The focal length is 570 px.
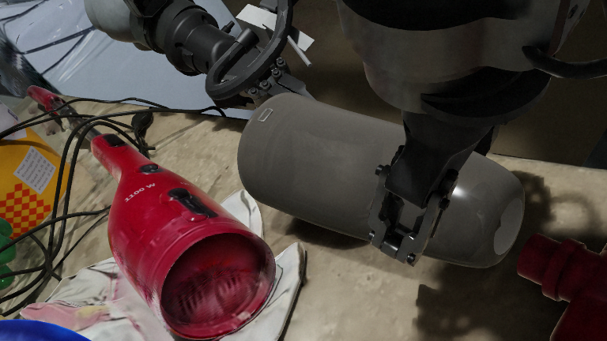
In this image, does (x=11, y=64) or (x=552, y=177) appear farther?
(x=11, y=64)

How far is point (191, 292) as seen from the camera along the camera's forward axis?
0.461 m

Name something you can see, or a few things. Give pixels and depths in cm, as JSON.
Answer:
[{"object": "black power cord", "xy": [64, 155], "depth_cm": 72.7}]

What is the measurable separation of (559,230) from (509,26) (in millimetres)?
249

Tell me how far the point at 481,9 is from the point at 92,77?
158.5 cm

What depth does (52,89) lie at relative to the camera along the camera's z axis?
1.596m

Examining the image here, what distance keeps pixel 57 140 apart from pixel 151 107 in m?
0.244

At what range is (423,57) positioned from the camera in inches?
8.26

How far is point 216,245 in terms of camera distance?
0.463m

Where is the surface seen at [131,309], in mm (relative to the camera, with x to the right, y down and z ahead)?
(-156, 126, 520)

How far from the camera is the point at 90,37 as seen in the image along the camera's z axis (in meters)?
1.603

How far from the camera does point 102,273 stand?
2.015 feet

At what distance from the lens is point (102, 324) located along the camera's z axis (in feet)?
1.675

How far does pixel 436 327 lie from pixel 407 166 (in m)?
0.152

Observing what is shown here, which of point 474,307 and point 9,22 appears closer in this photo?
point 474,307

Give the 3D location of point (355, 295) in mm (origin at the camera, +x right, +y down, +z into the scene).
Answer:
(41, 99, 455)

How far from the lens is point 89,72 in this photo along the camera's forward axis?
5.305 ft

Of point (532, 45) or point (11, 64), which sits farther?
point (11, 64)
